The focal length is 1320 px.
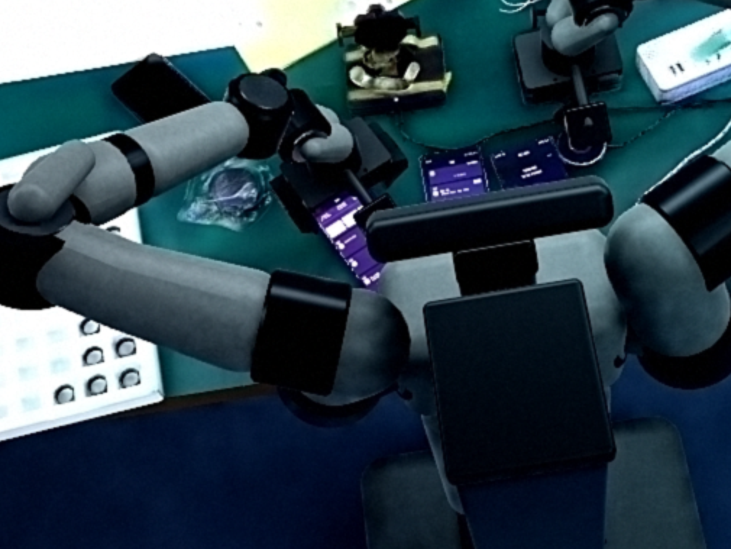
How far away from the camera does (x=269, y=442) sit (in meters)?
2.195

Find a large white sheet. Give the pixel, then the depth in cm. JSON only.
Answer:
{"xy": [44, 6], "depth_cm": 169.9}

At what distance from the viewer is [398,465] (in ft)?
6.330

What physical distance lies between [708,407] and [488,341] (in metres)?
1.330

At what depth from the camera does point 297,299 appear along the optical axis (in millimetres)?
965

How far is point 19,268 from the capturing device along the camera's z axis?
981 mm

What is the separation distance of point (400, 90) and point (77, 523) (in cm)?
104.3

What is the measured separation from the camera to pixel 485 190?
4.833ft

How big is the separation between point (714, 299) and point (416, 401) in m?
0.267

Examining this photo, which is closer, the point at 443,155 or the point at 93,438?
the point at 443,155

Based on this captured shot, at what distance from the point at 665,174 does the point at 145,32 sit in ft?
2.194

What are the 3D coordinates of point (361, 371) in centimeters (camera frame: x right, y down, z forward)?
(-0.3, 7.1, 96.6)

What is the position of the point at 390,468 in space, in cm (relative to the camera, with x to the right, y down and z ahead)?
(3.6, 28.3, 192.9)

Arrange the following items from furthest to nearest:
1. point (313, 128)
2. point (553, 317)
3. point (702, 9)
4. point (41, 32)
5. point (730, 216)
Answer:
1. point (41, 32)
2. point (702, 9)
3. point (313, 128)
4. point (730, 216)
5. point (553, 317)

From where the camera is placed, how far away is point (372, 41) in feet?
4.893

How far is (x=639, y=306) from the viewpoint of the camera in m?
0.984

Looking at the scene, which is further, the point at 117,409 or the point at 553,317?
the point at 117,409

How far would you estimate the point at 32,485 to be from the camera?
222.5cm
